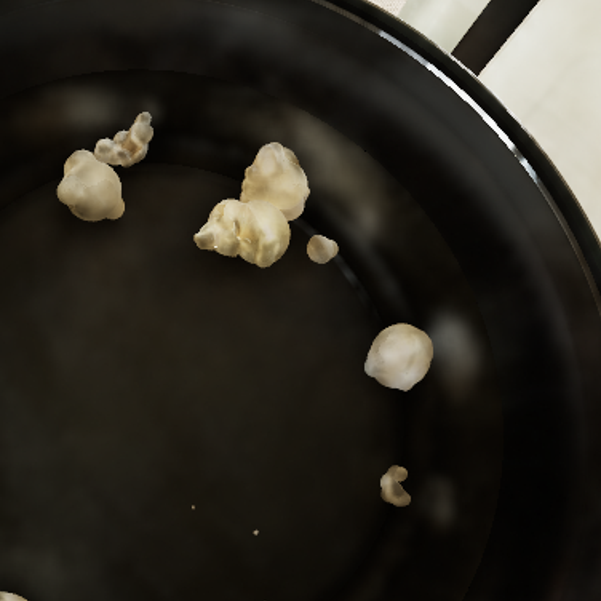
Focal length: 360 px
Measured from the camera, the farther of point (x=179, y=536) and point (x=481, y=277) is point (x=481, y=277).
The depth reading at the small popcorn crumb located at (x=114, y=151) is 7.5 cm.
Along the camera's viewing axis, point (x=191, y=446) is 6.4 cm out.
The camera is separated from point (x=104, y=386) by 6.1 cm.
